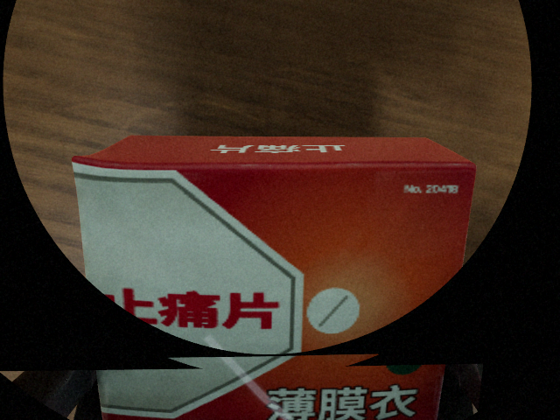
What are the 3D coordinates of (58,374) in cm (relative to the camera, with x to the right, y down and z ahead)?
(-3.9, 2.9, 8.0)

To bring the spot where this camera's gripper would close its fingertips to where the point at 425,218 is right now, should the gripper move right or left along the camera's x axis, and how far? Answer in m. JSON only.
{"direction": "right", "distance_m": 0.026}

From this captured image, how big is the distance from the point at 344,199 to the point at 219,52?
97mm

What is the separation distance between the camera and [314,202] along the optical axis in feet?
0.255

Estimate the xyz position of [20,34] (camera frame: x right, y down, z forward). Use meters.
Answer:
(-0.086, -0.058, 0.153)

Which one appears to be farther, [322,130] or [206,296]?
[322,130]

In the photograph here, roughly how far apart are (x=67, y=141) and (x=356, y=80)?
10.4cm

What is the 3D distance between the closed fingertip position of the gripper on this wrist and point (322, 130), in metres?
0.072

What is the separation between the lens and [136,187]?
78 mm

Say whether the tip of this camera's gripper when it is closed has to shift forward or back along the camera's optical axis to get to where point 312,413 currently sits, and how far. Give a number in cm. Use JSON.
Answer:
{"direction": "back", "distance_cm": 2.7}

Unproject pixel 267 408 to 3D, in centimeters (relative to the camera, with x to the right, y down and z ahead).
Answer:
(-0.2, 3.8, 8.8)

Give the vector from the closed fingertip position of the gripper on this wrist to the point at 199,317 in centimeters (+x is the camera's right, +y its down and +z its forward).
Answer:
(-1.3, -0.6, -3.4)

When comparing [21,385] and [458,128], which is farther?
[458,128]

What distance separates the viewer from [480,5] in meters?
0.147

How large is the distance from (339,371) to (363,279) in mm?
19

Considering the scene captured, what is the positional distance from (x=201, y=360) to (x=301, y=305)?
21mm

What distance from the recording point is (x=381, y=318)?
83 mm

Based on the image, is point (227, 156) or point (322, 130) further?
point (322, 130)

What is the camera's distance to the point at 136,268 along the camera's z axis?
81mm

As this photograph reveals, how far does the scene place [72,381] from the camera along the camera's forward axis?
0.273 feet

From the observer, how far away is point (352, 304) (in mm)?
82

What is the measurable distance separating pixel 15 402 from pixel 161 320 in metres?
0.070

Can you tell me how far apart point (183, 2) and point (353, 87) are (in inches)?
2.43

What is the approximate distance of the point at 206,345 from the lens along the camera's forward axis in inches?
3.28

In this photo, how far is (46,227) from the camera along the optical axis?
17.9 centimetres
